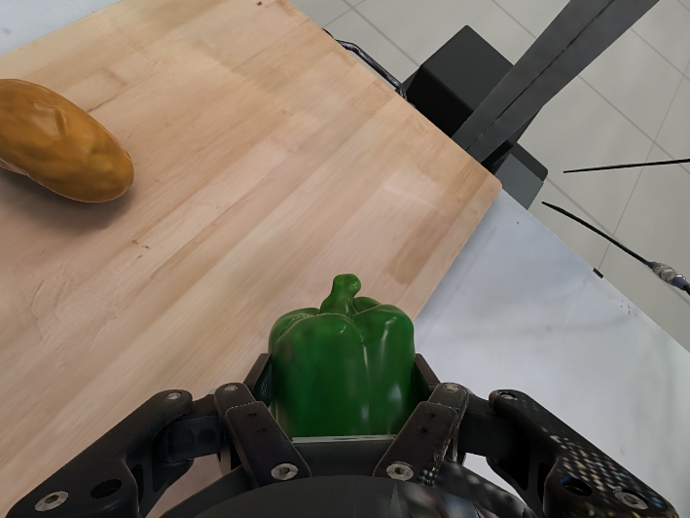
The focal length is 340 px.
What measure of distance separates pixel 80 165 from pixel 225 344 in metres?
0.132

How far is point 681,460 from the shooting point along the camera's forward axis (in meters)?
0.317

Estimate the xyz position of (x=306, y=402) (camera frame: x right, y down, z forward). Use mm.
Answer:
(-16, 60, 143)

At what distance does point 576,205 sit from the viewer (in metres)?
1.217

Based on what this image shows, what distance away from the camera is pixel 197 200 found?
0.818 feet

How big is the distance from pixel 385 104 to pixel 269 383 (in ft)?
0.908

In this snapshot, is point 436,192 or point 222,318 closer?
point 222,318

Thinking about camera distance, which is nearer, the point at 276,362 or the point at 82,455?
the point at 82,455

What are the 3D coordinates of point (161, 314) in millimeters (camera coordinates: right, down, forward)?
(-118, 36, 218)

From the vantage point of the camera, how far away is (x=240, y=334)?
0.747 feet

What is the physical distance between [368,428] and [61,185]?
20.7cm

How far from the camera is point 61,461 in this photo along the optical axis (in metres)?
0.181

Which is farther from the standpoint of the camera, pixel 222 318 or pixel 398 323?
pixel 222 318

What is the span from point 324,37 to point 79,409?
35.7cm

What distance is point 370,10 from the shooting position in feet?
4.092

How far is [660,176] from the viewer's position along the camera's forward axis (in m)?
1.409

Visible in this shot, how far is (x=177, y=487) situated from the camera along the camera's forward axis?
0.628ft

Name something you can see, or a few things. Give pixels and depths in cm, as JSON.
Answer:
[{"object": "yellow-brown rounded vegetable", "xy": [78, 163], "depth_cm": 18.9}]
